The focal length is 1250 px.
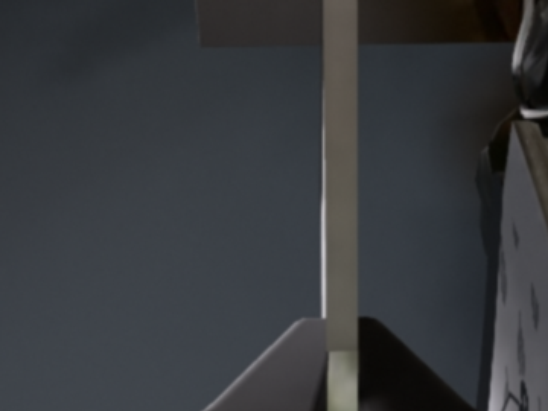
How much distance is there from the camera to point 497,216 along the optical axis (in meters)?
0.375

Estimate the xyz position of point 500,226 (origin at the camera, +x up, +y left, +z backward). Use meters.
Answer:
(-0.006, -0.067, -0.370)

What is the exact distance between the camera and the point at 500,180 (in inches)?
14.44

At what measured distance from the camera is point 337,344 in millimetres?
79

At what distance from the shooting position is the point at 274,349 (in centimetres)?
9.9

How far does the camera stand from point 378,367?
0.301 ft

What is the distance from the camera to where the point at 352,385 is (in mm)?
83

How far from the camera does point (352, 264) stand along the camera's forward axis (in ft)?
0.255

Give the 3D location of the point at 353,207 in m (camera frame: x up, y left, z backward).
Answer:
(0.000, -0.005, -0.077)

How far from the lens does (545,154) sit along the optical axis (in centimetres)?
32.6

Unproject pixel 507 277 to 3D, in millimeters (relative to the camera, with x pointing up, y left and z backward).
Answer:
(-21, -68, -361)

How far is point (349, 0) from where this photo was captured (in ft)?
0.239
